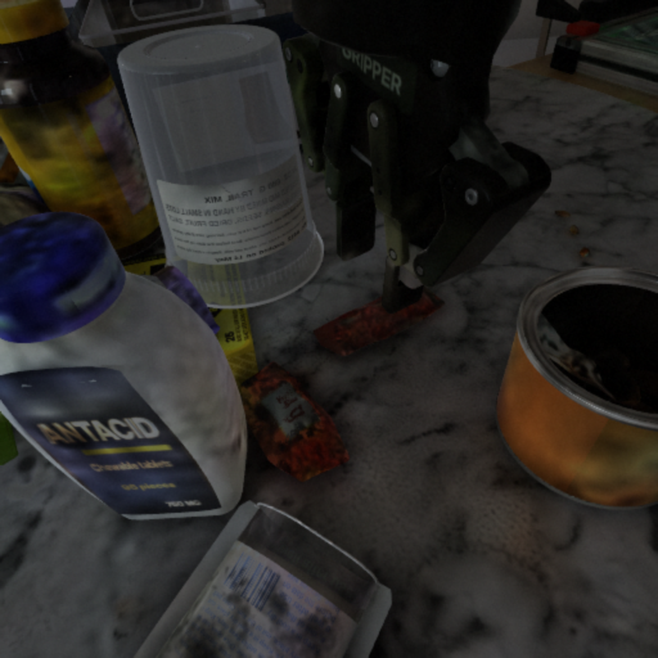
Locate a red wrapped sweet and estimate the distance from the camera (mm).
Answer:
(294,435), 217 mm

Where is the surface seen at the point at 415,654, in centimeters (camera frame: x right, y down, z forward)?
(3.1, 11.7, 16.6)

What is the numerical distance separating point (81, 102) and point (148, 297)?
211mm

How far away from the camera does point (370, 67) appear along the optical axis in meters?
0.164

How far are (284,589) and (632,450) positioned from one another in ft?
0.433

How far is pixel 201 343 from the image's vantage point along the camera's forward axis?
0.503 feet

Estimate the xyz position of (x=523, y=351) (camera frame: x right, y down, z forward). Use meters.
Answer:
(0.078, 0.009, 0.184)

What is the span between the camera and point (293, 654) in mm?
148

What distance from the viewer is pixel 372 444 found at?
0.743 ft

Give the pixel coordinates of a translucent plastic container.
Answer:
(243, 168)

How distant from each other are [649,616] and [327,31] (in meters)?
0.226

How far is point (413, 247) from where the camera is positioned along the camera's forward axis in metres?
0.193

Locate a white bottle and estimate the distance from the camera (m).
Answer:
[160,437], 0.153 m

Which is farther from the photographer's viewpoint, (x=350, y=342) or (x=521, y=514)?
(x=350, y=342)

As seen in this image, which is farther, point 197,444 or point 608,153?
point 608,153

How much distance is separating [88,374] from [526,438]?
0.171 meters

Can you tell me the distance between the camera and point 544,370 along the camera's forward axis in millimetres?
169

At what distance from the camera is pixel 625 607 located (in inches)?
6.70

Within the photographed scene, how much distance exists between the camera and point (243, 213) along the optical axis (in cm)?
26.4

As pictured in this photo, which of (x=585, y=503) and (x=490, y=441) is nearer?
(x=585, y=503)
